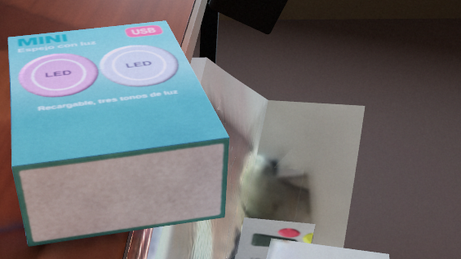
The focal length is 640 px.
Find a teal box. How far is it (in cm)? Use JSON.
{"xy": [115, 91], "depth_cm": 30.1}
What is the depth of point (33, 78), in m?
0.31
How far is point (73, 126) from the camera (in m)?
0.28
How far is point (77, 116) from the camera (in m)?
0.28
